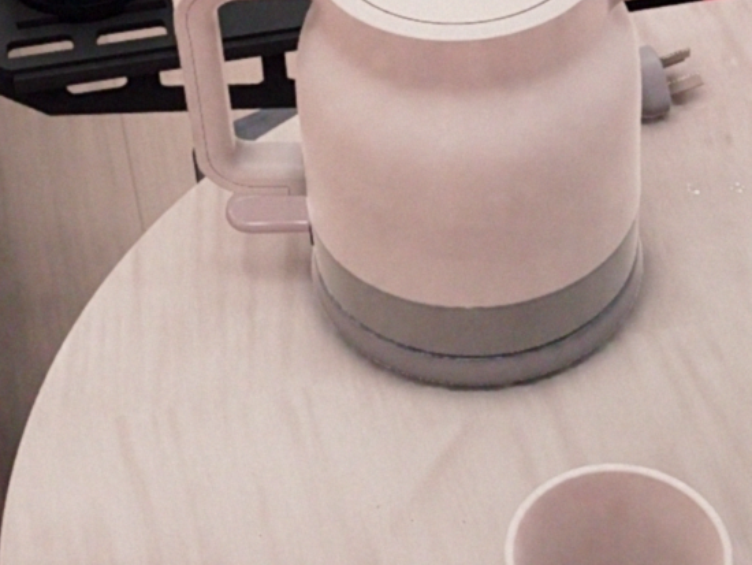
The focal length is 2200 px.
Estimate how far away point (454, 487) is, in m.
0.888
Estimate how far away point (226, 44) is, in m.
1.158
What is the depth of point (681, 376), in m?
0.919
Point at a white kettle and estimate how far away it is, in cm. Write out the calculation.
Position in the image: (430, 23)
Opposite edges: (183, 77), (639, 120)
Size in the image = sqrt((639 - 183)^2 + (120 - 77)^2) = 458 px
True size ≈ 18.4 cm
Depth = focal length * true size / size in the image = 2200 * 18.4 / 458 = 88.4 cm
